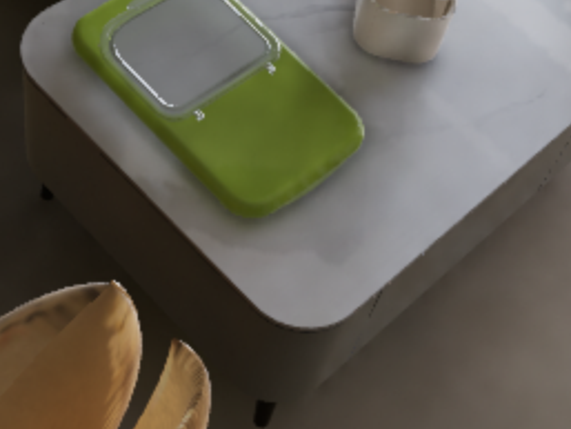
The camera sees pixel (565, 123) at a depth of 1.64 metres.
From the lens, the green box lid at (178, 16) is about 1.58 metres away.
From where the picture was taken, pixel (294, 321) is about 1.42 metres away.
Along the camera's viewing axis, pixel (345, 16) is 1.67 metres out.
